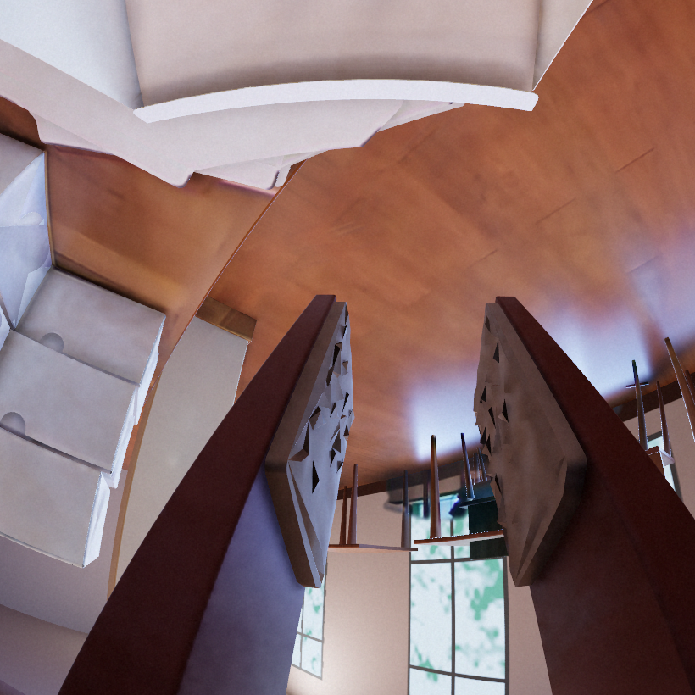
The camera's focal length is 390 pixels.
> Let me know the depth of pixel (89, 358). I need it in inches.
Around 10.0 in.
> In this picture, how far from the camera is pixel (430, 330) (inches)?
Around 62.0 in.
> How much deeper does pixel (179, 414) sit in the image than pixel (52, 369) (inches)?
Around 40.6 in.
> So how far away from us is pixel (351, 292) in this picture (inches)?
Around 55.8 in.
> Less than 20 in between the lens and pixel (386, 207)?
Nope.
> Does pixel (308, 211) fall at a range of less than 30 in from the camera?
Nope.
